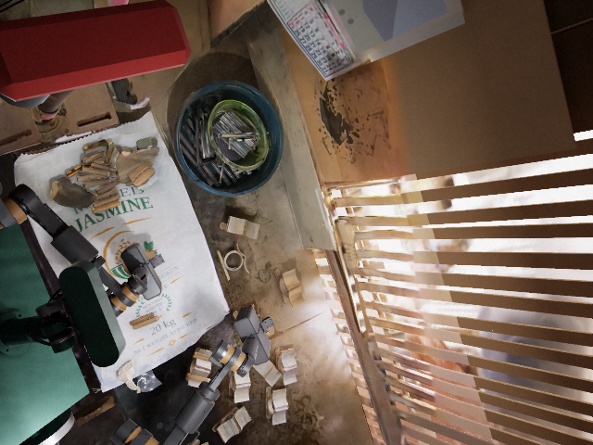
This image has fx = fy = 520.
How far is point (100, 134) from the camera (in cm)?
147.1
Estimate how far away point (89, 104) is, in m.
1.441
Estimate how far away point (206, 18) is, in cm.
169.3
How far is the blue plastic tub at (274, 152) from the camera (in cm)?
160.4
